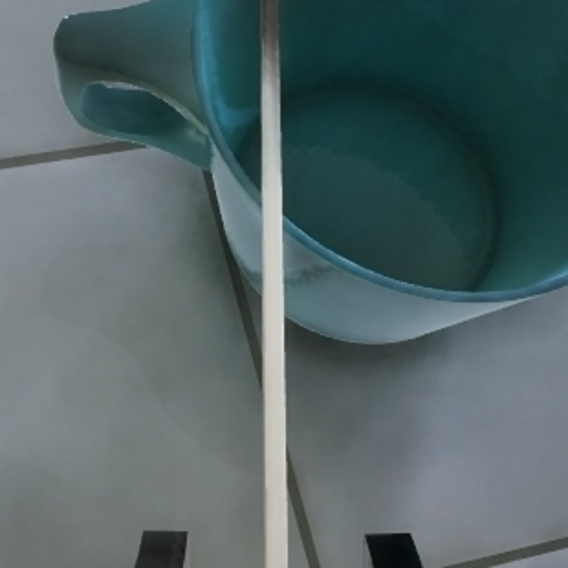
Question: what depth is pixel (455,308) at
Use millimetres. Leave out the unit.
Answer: 240

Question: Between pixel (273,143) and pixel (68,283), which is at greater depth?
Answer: pixel (68,283)

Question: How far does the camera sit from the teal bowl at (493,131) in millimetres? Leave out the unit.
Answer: 309

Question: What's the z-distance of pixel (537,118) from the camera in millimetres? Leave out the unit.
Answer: 297

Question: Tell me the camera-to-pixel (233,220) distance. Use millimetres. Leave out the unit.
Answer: 263

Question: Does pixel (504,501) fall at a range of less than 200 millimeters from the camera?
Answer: nope

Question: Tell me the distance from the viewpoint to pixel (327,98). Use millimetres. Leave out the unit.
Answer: 313

